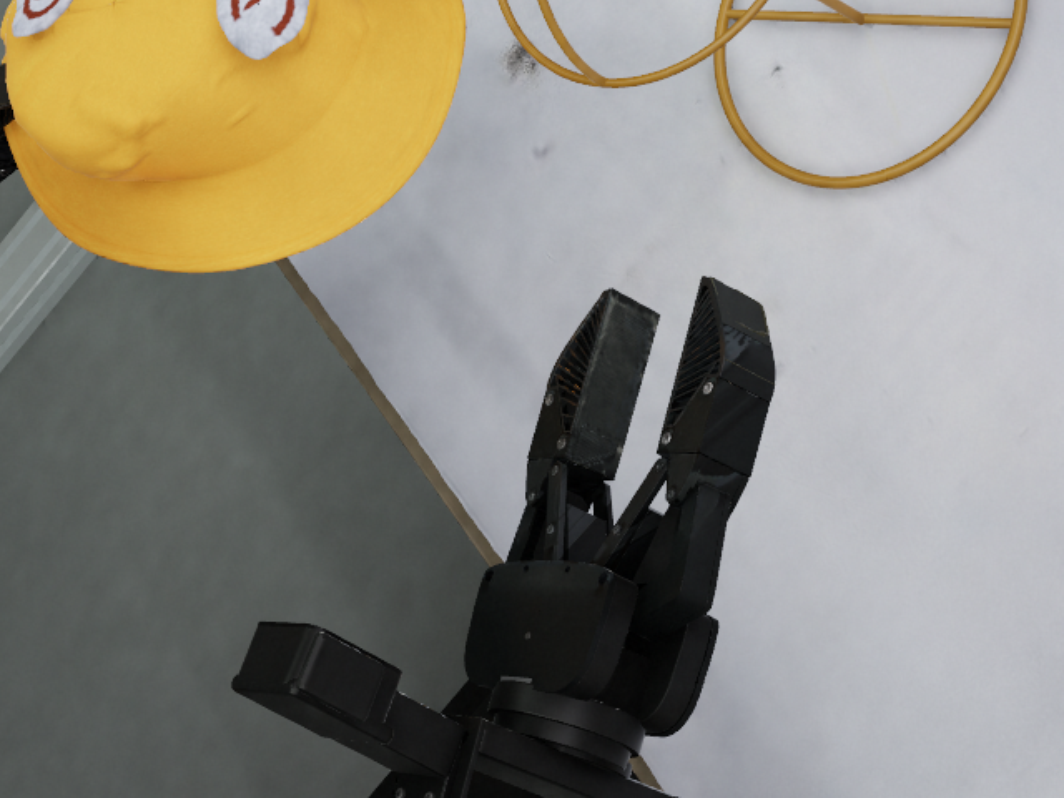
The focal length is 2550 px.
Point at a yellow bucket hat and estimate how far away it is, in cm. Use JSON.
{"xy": [256, 80], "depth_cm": 109.6}
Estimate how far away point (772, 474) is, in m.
1.14
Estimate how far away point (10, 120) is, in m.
1.22
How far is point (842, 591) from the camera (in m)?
1.10
